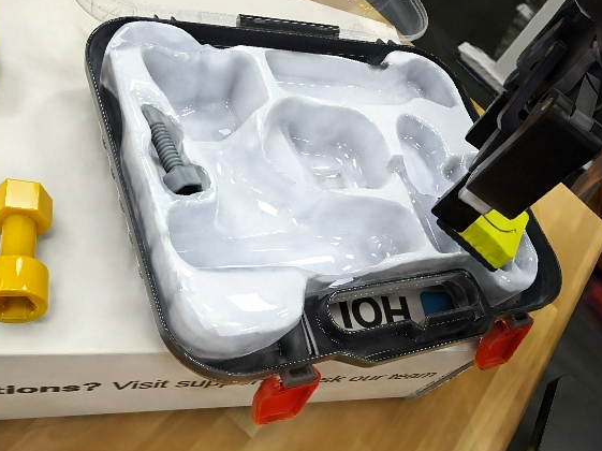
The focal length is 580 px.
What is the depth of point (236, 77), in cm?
37.4
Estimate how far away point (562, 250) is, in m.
0.684
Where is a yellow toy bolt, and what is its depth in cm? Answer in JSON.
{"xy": [10, 278], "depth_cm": 25.8}
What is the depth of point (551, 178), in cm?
24.4
